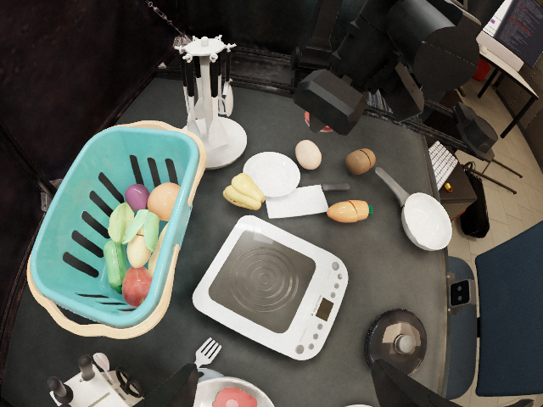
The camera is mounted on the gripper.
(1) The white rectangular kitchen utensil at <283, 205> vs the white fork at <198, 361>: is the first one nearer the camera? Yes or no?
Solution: No
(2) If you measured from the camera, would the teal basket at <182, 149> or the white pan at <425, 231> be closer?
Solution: teal basket
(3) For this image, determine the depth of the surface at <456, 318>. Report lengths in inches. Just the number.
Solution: 23.8
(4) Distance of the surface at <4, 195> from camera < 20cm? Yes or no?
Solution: No
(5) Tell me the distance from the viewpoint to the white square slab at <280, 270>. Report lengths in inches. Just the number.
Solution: 12.9
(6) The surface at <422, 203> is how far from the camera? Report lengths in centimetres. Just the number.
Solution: 44.3
